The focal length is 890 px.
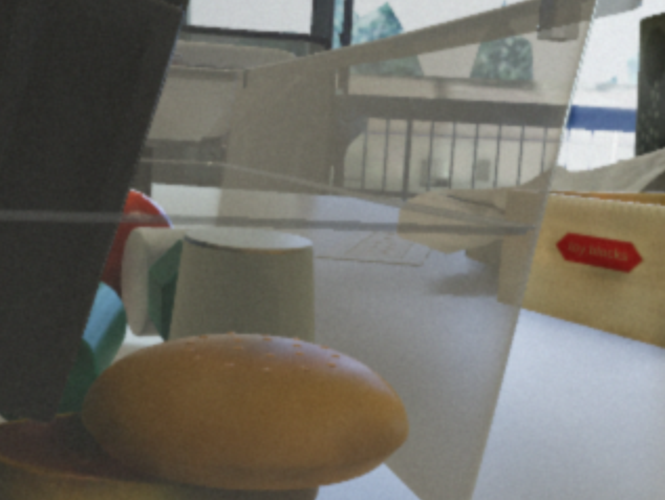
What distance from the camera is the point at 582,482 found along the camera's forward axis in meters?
0.23

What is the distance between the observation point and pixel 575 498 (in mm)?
215

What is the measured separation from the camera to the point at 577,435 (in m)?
0.26

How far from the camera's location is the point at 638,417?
287 millimetres

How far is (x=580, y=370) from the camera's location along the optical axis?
1.126ft
